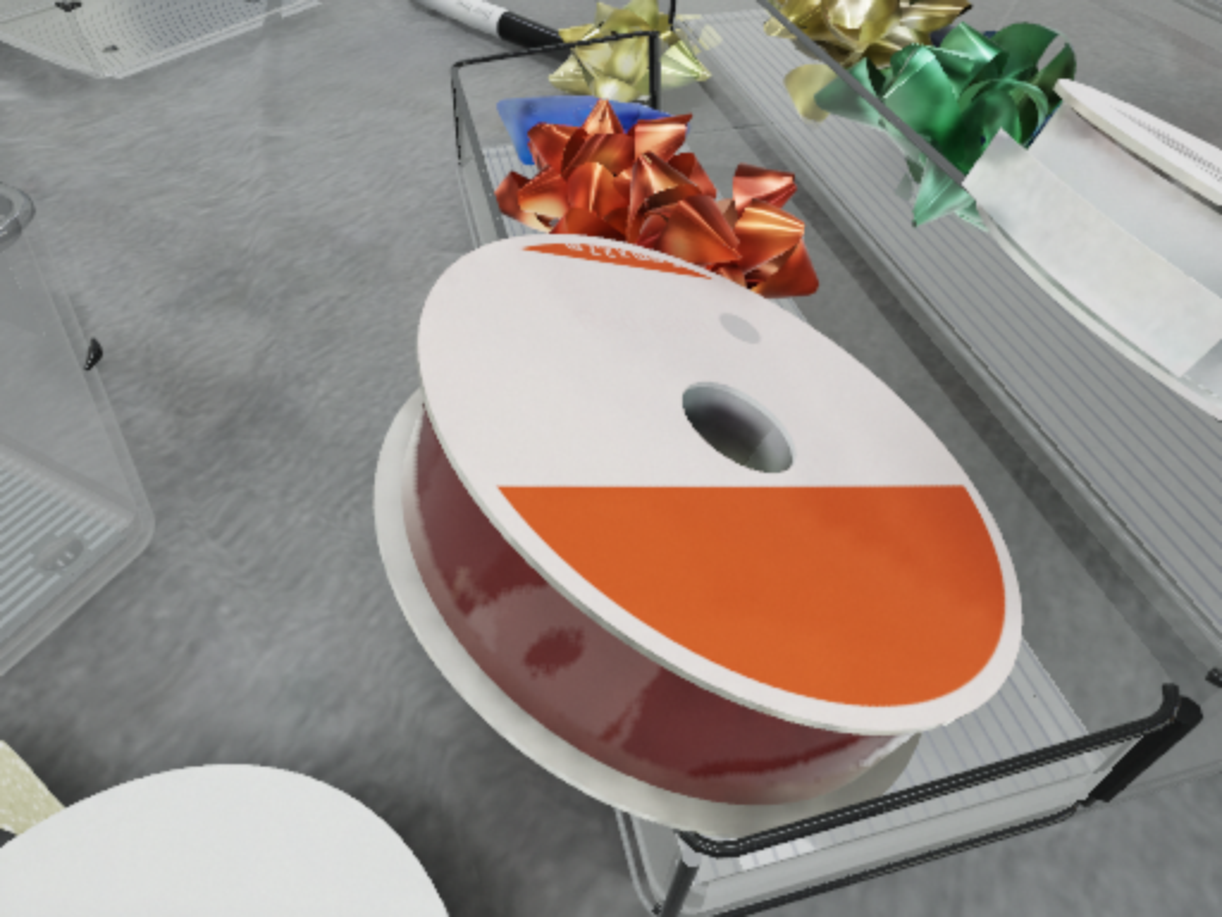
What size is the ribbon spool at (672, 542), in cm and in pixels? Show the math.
Actual size ≈ 7.7 cm
Endpoints: (418, 338), (918, 739)
Apparent size = sqrt((918 - 418)^2 + (739 - 338)^2) = 641 px
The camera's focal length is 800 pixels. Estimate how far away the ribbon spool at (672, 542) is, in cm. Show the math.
Distance from the camera = focal length * actual size / apparent size = 800 * 7.7 / 641 = 9.6 cm
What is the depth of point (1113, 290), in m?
0.099
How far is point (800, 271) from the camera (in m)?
0.178
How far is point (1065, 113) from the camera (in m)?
0.115
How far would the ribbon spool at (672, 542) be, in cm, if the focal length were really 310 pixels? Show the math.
Distance from the camera = focal length * actual size / apparent size = 310 * 7.7 / 641 = 3.7 cm
